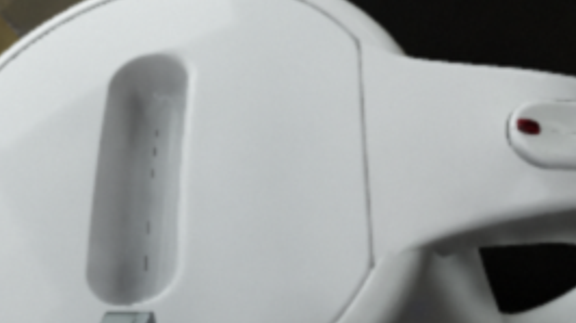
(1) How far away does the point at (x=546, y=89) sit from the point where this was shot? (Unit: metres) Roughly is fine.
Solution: 0.20m
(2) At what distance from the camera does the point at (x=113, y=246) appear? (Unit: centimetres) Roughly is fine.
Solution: 21cm
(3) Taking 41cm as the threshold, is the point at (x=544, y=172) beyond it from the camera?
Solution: nope
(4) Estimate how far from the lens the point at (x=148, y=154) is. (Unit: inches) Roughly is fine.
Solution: 9in
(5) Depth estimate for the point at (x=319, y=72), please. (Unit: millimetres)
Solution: 213mm
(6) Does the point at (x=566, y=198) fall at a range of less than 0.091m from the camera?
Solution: nope
